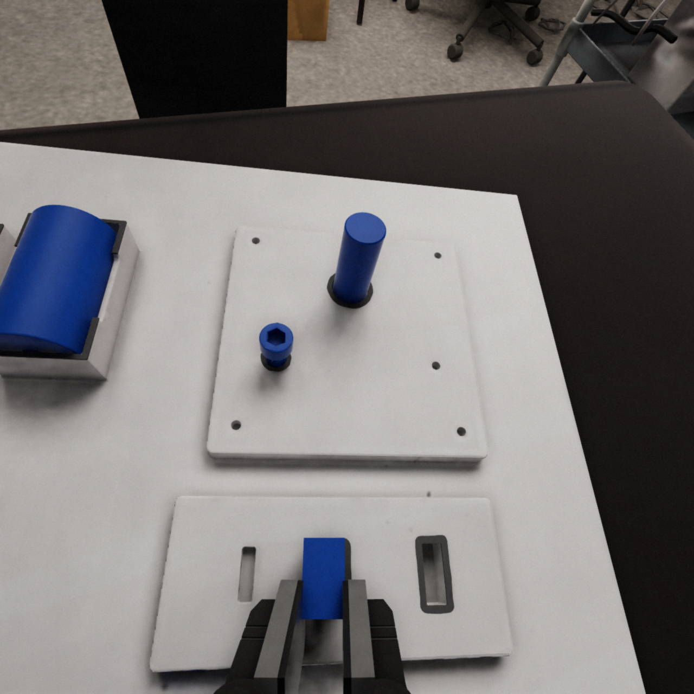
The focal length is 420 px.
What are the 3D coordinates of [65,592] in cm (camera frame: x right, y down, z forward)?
(-9.2, 8.0, 13.9)

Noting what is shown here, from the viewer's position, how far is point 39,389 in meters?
0.17

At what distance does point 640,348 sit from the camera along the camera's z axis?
22.5 centimetres

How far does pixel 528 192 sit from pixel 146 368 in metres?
0.24

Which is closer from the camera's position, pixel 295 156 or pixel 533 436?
pixel 533 436

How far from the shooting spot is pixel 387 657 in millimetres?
100

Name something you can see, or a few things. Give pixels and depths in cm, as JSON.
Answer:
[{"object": "cart", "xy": [622, 50], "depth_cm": 114.2}, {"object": "small blue fastener", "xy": [279, 348], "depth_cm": 15.9}, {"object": "blue peg", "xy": [362, 259], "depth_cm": 16.6}]

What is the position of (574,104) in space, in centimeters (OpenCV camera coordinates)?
(17.1, -18.1, 31.8)

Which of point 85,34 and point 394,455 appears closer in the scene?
point 394,455

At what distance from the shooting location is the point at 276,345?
0.16m

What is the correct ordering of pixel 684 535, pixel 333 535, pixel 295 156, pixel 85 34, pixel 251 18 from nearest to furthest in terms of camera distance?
pixel 333 535 < pixel 684 535 < pixel 295 156 < pixel 251 18 < pixel 85 34

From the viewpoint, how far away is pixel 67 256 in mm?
159

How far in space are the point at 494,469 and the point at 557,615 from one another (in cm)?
5.4

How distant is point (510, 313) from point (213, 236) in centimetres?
15.3

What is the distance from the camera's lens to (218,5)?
1.104 ft

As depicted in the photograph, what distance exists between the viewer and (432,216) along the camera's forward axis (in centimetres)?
23.7

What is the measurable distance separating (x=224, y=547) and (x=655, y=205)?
0.32 meters

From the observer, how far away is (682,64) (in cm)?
95.9
